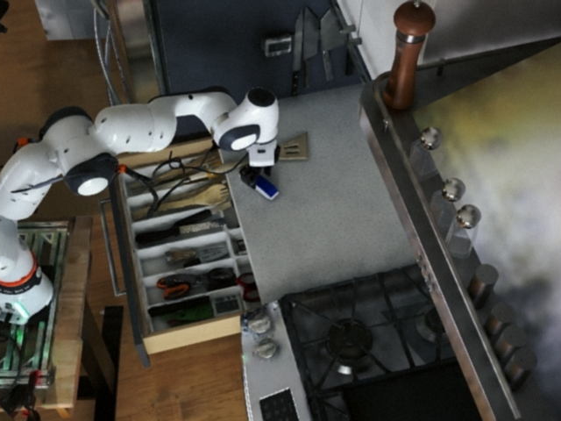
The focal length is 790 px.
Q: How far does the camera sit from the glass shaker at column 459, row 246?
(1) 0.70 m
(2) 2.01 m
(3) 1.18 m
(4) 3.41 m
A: 3
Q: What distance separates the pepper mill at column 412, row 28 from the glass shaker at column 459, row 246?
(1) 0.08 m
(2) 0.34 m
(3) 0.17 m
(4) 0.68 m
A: 2
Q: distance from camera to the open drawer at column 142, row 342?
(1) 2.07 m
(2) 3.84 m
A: 1
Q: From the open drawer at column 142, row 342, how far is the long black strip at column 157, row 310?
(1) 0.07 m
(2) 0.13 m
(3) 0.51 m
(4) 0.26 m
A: 2
